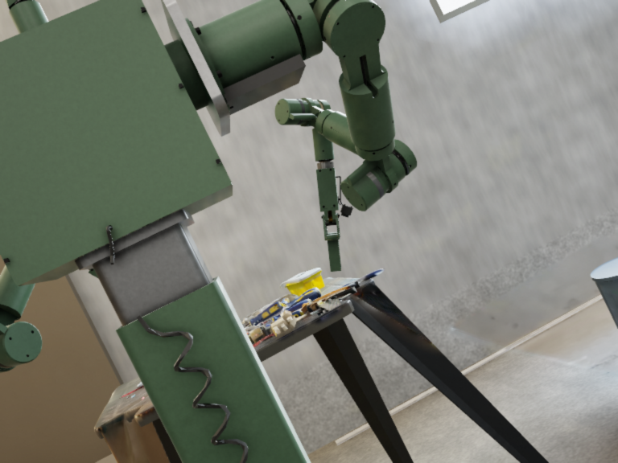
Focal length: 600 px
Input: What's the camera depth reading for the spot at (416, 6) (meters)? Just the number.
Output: 2.6
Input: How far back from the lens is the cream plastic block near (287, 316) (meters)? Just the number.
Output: 1.2
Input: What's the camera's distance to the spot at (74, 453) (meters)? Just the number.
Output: 2.3
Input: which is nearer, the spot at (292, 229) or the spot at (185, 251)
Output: spot at (185, 251)
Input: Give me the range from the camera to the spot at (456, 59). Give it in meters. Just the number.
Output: 2.6
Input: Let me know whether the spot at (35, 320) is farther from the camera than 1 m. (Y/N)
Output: Y
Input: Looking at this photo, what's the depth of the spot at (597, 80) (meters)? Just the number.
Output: 2.7
